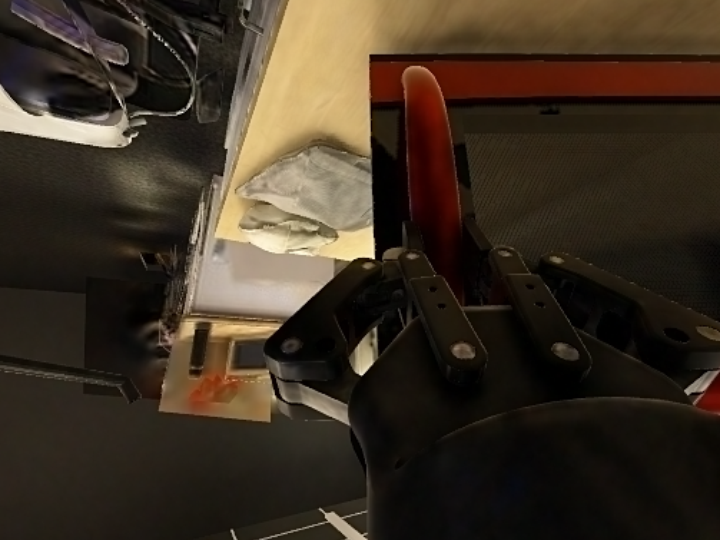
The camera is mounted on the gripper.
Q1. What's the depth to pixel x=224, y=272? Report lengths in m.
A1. 1.611 m

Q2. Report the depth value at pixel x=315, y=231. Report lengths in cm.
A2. 53.1 cm

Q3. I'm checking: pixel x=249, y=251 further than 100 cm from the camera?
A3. yes

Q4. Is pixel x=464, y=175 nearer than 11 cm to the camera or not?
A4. no

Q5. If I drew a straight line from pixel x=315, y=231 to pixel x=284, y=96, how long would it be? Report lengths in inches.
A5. 9.5 in

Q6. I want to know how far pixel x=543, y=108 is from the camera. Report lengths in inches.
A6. 9.0 in

